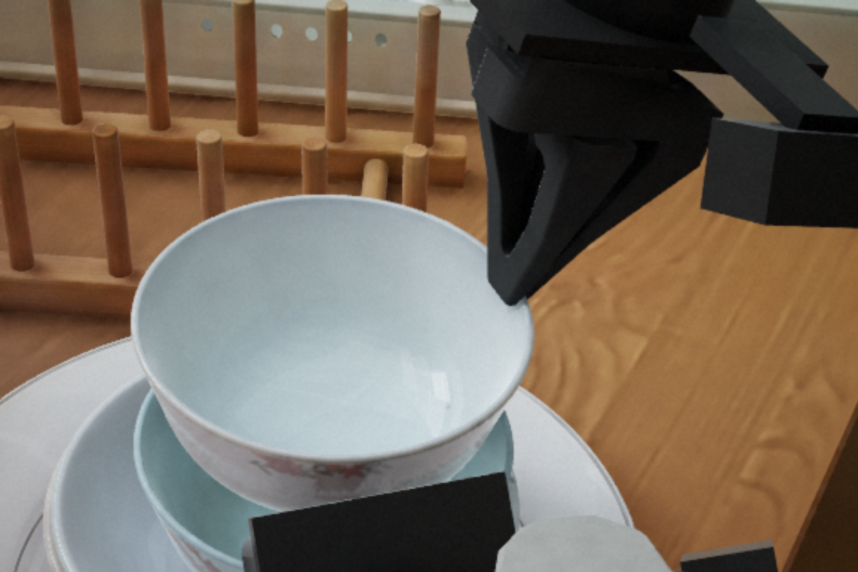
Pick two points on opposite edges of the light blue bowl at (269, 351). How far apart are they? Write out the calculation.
Actual span ≈ 11.3 cm
Edges: (147, 379), (529, 308)
Span in the image = √((529 - 147)² + (379 - 308)²) = 389 px
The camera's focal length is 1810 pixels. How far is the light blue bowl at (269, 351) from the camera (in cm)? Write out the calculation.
Distance = focal length · actual span / span in the image = 1810 · 11.3 / 389 = 52.6 cm
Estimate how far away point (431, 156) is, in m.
0.801
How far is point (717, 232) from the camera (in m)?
0.800
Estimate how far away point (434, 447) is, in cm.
49.0
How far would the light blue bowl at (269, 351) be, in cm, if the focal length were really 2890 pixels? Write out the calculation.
Distance = focal length · actual span / span in the image = 2890 · 11.3 / 389 = 84.0 cm
